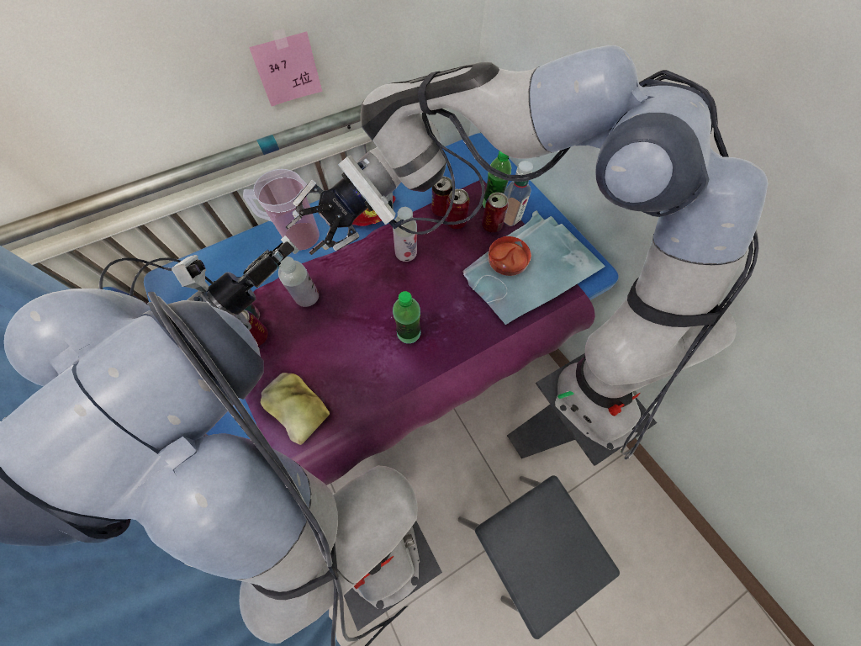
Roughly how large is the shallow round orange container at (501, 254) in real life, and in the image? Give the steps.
Real span: about 12.1 cm
Edges: (488, 256), (531, 256)
Span in the image = 531 - 488 = 43 px
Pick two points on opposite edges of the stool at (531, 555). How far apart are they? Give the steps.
Real span: about 29.7 cm
Edges: (499, 577), (585, 520)
Span in the image = sqrt((585 - 499)^2 + (577 - 520)^2) = 103 px
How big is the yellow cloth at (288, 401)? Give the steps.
Real span: about 16.5 cm
Edges: (270, 382), (315, 430)
Span in the image = sqrt((315 - 270)^2 + (430 - 382)^2) = 66 px
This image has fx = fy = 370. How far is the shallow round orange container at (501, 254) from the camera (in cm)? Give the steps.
Distance = focal length * real span / span in the image = 370 * 12.1 / 43 = 104.1 cm
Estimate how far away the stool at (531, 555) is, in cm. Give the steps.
Distance = focal length * real span / span in the image = 370 * 29.7 / 103 = 106.7 cm
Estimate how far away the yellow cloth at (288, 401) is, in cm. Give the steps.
Distance = focal length * real span / span in the image = 370 * 16.5 / 66 = 92.5 cm
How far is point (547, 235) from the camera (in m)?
1.123
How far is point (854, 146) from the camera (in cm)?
58.4
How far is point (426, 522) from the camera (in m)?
1.478
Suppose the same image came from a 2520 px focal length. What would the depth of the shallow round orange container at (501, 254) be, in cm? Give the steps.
Distance = focal length * real span / span in the image = 2520 * 12.1 / 43 = 709.1 cm
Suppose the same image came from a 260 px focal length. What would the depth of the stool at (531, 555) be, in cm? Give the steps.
Distance = focal length * real span / span in the image = 260 * 29.7 / 103 = 75.0 cm
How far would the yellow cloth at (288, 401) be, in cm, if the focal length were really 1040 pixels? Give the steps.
Distance = focal length * real span / span in the image = 1040 * 16.5 / 66 = 260.0 cm
